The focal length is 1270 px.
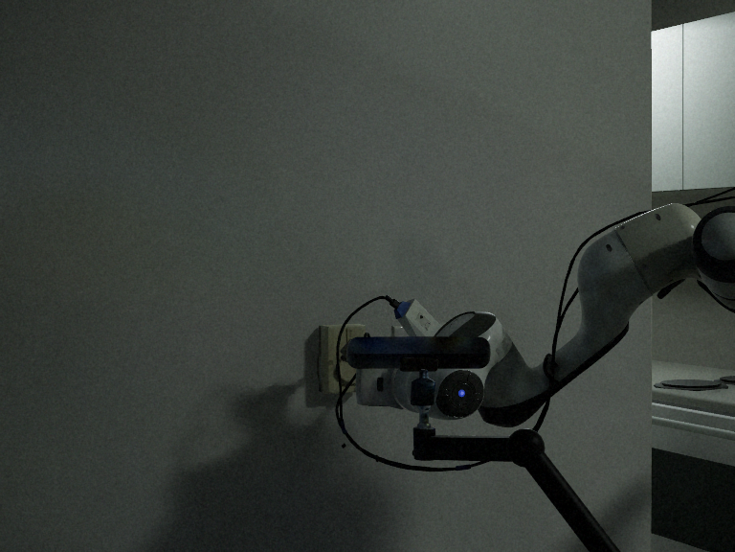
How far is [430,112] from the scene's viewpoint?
88.24 inches

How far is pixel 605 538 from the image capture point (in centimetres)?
139.7

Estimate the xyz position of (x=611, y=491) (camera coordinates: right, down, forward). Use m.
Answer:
(0.466, 0.411, 2.431)

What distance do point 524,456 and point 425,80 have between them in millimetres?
984

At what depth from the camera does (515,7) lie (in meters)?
2.313

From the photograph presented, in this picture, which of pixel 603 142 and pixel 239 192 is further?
pixel 603 142

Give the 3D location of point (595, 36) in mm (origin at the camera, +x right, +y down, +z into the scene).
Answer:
(429, -449, 2391)

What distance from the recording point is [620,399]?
2.434 m

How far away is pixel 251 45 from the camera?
6.870 ft

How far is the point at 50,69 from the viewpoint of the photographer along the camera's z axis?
6.408 ft

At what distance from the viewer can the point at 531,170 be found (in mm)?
2335

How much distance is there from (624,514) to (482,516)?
1.041ft

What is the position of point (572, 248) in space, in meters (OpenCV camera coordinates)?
(0.384, -0.051, 2.378)

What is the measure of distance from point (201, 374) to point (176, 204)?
0.278 m

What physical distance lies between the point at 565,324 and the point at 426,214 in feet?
1.171

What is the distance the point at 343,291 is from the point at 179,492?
0.432 m

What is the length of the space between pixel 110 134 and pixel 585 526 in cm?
100.8

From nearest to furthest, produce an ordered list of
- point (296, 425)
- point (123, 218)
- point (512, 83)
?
point (123, 218) < point (296, 425) < point (512, 83)

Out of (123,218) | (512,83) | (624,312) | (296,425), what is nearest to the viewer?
(624,312)

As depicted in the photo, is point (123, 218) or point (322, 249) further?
point (322, 249)

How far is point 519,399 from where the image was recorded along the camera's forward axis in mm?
1870

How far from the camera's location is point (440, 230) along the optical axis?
7.400 feet
